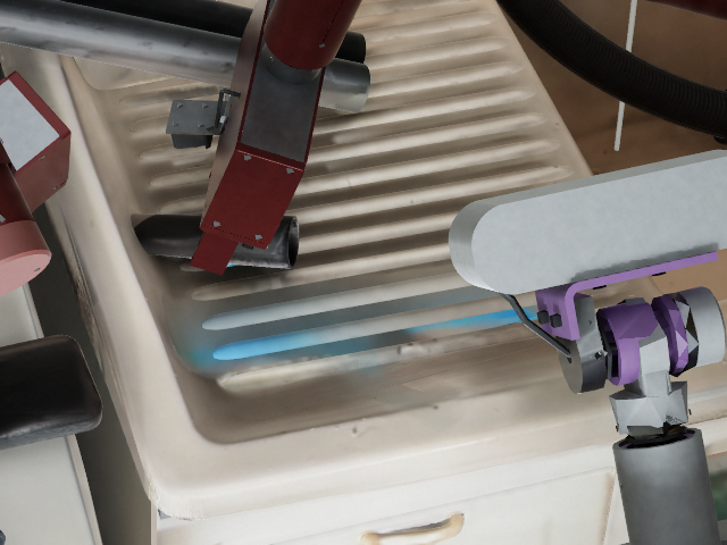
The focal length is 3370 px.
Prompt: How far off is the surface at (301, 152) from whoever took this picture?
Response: Depth: 2.01 metres.

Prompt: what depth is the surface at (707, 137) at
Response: Looks like 2.66 metres.

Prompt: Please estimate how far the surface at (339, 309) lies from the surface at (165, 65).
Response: My estimate is 0.20 metres.

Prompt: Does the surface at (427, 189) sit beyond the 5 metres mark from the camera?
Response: Nope.

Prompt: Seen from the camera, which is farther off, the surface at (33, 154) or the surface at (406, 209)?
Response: My answer is the surface at (406, 209).

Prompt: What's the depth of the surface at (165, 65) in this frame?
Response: It's roughly 2.22 metres from the lens.

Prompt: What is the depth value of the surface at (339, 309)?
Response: Around 2.18 metres.

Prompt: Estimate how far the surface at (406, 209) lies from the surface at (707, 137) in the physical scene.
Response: The distance is about 0.49 metres.

